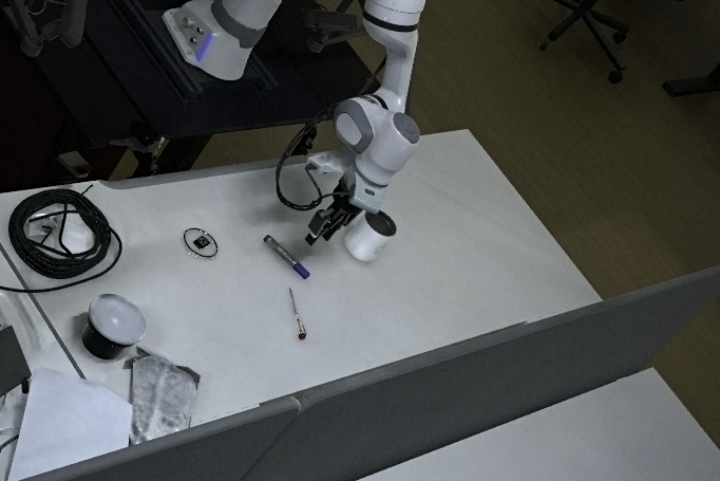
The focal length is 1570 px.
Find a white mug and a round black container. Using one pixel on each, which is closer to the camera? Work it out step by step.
White mug: at (363, 238), depth: about 350.8 cm
Round black container: at (122, 319), depth: about 289.3 cm
Compare the depths: 289.3 < 350.8
Closer: round black container
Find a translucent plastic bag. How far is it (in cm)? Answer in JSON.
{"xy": [173, 387], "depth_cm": 293.7}
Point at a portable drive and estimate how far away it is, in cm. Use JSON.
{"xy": [3, 355], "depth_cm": 278.8}
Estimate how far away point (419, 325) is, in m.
3.51
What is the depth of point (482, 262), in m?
3.81
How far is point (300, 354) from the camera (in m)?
3.23
